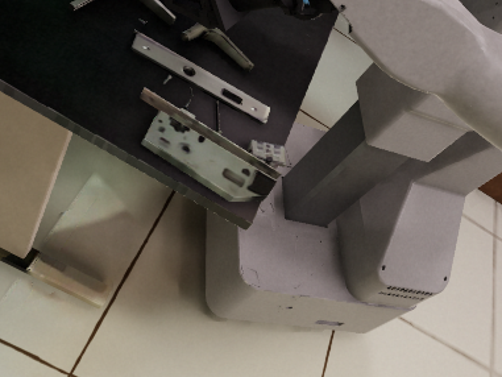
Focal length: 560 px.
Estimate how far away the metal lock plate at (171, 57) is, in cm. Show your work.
True size: about 18.3 cm
Edge pixels: (134, 40), (267, 116)
Size in the image = sqrt((267 - 134)^2 + (116 - 40)^2) = 153 px
Depth = focal length * true size / size in the image = 560 * 18.3 / 153 = 67.0 cm
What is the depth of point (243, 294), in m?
1.21
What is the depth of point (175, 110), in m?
0.62
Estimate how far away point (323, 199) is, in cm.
125.4
